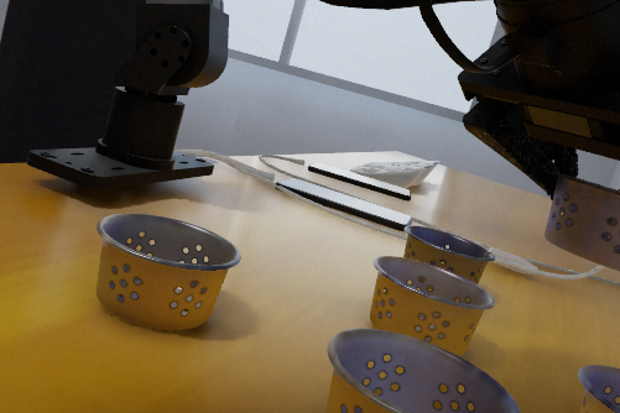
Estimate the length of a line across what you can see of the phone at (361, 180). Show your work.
Actual span: about 15.5 cm
Endpoints: (309, 165), (410, 196)
Apparent span = sqrt((410 - 309)^2 + (196 - 165)^2) = 106 px
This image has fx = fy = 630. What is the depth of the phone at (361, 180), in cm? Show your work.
Distance = focal length * actual span / apparent span = 630 * 15.5 / 106 = 92.1 cm
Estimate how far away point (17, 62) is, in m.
1.11
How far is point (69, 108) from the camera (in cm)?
127.0
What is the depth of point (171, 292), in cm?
29.2
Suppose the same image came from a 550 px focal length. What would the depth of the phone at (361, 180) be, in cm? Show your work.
Distance = focal length * actual span / apparent span = 550 * 15.5 / 106 = 80.4 cm
